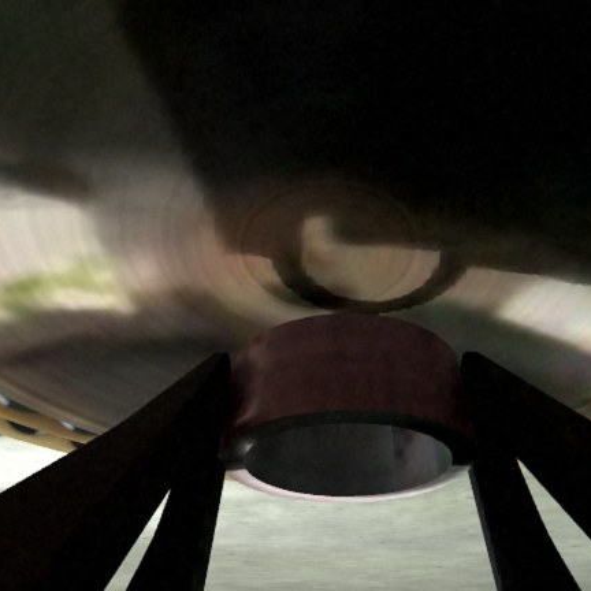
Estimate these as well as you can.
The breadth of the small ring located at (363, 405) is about 4.5 centimeters.
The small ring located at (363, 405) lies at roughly 6.8 centimeters from the camera.
